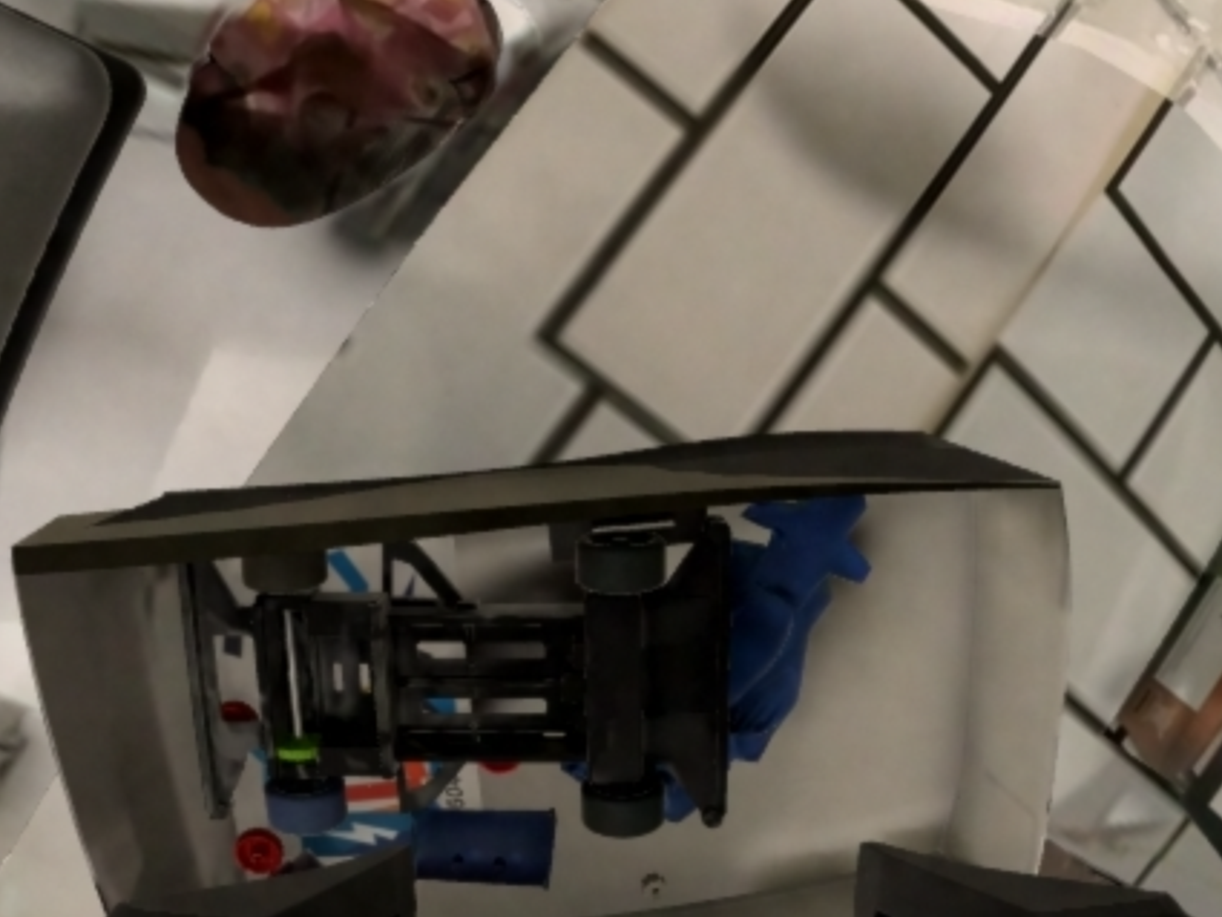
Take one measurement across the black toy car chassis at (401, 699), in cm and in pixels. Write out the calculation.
Real size ≈ 13.9 cm
Endpoints: (192, 717), (730, 671)
Apparent size = √((730 − 192)² + (717 − 671)²) = 540 px
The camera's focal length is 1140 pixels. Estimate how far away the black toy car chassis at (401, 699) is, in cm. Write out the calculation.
Depth = focal length × real size ÷ apparent size = 1140 × 13.9 ÷ 540 = 29.3 cm
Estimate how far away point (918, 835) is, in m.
0.329
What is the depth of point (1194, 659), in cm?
36.1
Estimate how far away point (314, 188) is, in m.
0.840
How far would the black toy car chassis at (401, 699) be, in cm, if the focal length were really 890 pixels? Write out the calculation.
Depth = focal length × real size ÷ apparent size = 890 × 13.9 ÷ 540 = 22.9 cm
